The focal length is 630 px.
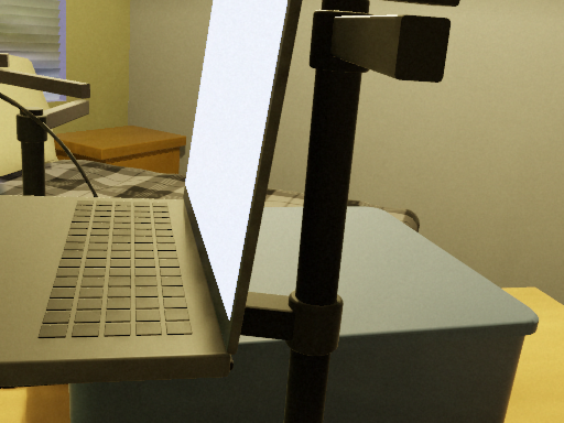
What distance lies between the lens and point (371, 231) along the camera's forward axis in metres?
0.922

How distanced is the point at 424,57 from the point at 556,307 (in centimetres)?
104.9

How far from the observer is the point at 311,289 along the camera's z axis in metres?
0.462

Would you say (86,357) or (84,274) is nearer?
(86,357)

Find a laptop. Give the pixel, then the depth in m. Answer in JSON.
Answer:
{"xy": [161, 262], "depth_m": 0.482}

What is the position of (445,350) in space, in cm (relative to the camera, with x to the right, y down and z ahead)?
(17.0, 14.5, 65.3)

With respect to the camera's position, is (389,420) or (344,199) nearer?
(344,199)

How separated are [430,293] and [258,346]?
0.238m

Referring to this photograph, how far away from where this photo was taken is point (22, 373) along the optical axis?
0.333 meters

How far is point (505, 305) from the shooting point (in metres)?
0.701

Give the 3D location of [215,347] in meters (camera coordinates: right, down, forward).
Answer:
(-0.039, 0.079, 0.365)

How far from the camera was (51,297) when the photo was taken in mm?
407

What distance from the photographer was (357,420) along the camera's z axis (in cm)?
64.9

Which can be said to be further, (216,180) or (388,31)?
(216,180)

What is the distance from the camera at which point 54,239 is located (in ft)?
1.681

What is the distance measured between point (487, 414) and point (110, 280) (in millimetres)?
469

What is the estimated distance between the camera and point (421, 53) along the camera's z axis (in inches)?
9.83

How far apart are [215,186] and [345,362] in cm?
25.6
